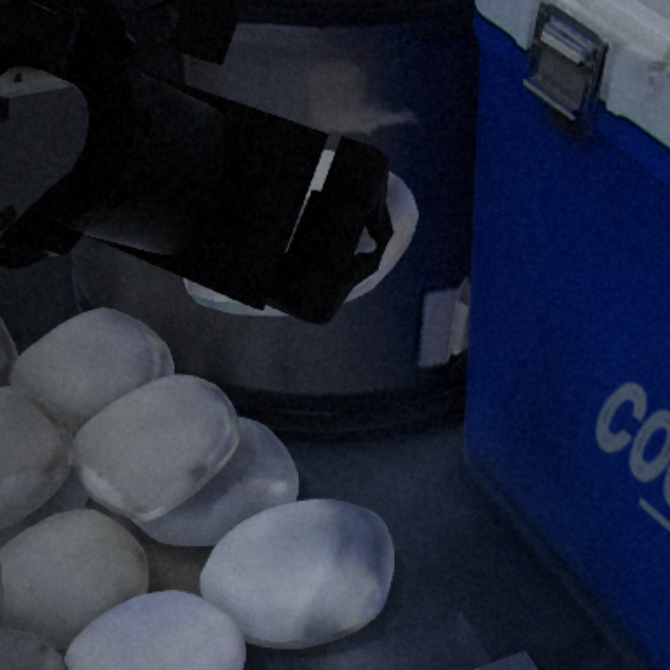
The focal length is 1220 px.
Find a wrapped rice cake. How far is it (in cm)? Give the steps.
Location: (189, 416)
Opposite edges: (87, 492), (228, 398)
Span in pixels = √((228 - 87)² + (492 - 398)²) = 169 px
True span ≈ 9.9 cm
Distance from the camera = focal length · true span / span in pixels = 1220 · 9.9 / 169 = 71.5 cm
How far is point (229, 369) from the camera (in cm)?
78.3
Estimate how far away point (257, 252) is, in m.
0.421
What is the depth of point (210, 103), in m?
0.435
